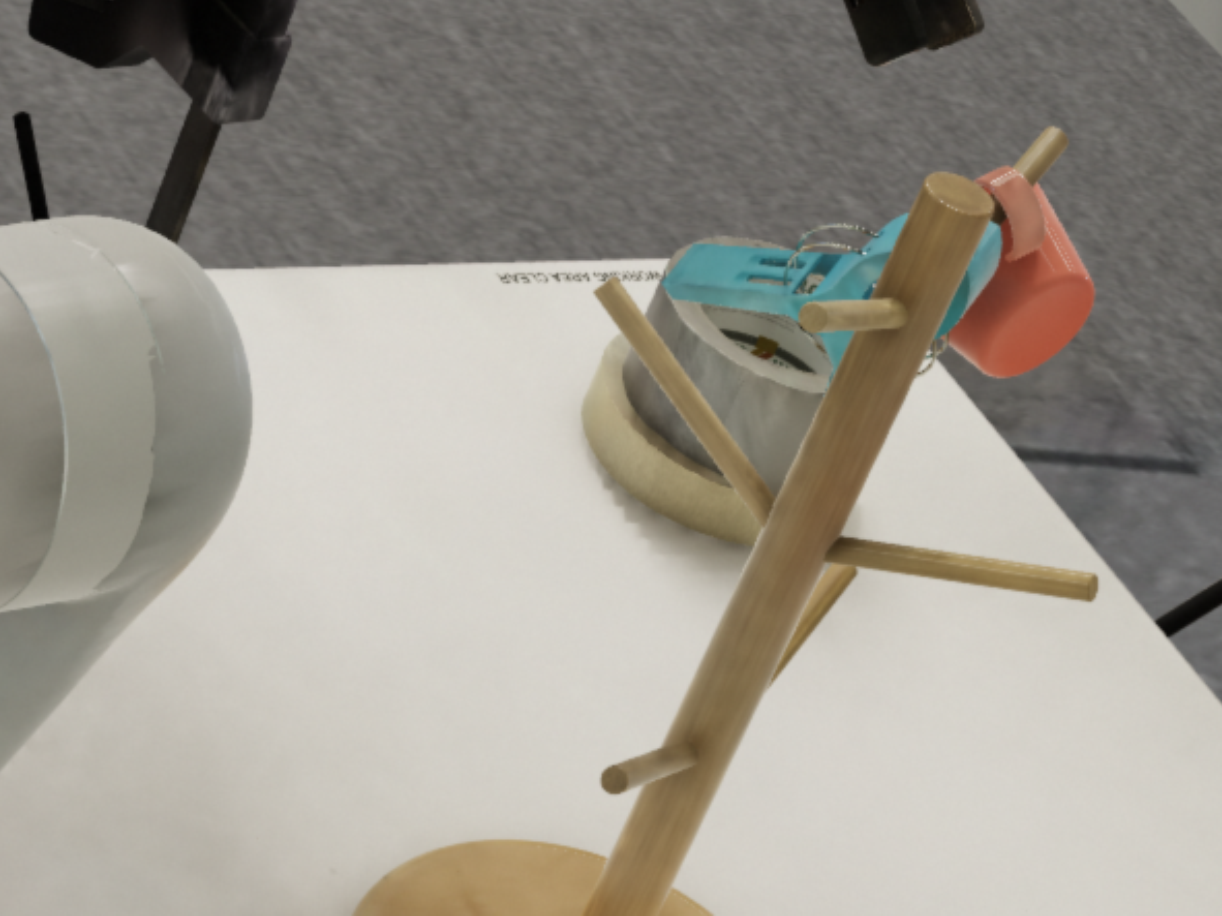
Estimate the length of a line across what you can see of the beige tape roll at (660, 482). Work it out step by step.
Real span ≈ 8.4 cm
Edges: (593, 374), (711, 537)
Apparent span = √((711 - 593)² + (537 - 374)²) = 201 px
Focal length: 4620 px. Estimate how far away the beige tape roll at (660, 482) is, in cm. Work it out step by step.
Distance = focal length · real span / apparent span = 4620 · 8.4 / 201 = 193.1 cm
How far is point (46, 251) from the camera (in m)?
1.08
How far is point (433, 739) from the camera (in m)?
1.64
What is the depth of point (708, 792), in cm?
147.6
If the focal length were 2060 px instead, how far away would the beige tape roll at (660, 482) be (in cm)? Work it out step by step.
Distance = focal length · real span / apparent span = 2060 · 8.4 / 201 = 86.1 cm
